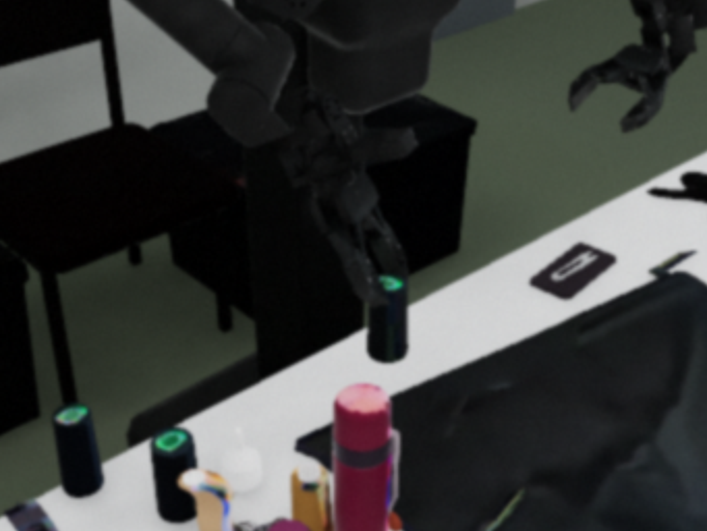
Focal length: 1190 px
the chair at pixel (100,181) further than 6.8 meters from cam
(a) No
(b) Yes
a

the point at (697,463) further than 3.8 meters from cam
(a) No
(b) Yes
a

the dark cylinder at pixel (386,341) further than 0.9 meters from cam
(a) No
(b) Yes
b

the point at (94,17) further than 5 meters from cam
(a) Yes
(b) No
b

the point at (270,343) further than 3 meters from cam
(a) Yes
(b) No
b

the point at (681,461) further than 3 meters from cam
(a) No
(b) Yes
a

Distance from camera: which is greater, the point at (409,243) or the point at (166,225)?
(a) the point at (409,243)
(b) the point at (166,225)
a

